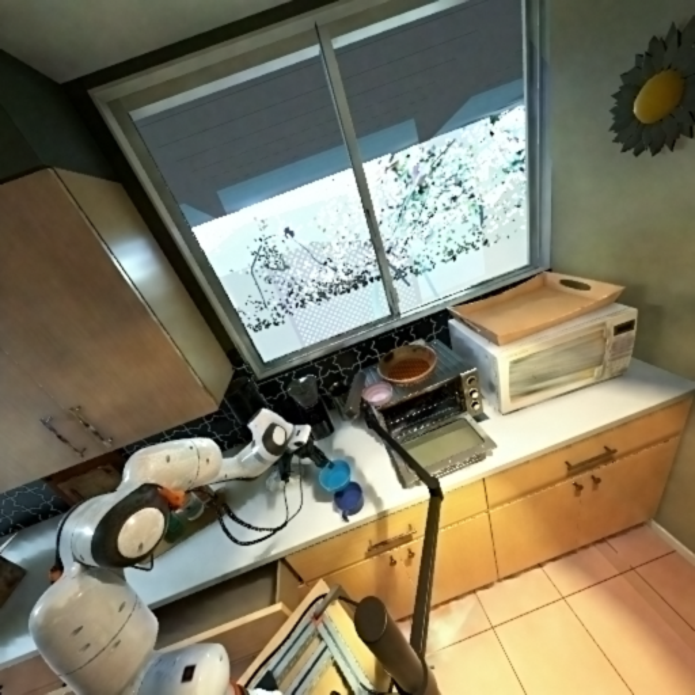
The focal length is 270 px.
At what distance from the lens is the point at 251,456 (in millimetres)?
804

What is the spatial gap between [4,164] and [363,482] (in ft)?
4.52

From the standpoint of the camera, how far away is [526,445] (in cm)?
97.9

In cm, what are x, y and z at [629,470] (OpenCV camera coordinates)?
(116.4, 50.8, 112.2)

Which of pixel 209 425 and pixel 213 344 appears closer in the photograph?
pixel 213 344

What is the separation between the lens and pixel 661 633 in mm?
1107

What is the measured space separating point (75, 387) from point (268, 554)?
2.832 feet

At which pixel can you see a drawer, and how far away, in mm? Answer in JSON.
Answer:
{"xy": [526, 477], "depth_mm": 1020}

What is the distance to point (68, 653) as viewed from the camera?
1.287 feet

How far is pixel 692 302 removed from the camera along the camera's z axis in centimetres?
90.2

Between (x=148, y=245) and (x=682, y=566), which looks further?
(x=682, y=566)

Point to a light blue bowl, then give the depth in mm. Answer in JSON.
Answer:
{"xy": [340, 482], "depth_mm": 972}

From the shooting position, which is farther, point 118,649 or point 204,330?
point 204,330

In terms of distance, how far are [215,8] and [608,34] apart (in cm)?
121.1

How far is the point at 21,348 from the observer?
2.729 ft

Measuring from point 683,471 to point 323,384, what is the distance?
5.232 feet

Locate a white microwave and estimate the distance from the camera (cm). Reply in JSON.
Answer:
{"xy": [517, 369], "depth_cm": 100.1}

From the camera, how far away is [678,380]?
3.300 feet

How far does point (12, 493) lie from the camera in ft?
4.56

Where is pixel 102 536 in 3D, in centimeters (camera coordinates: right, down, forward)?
(-37.3, 28.9, 41.4)

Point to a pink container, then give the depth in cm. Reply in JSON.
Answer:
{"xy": [382, 397], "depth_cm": 105.8}
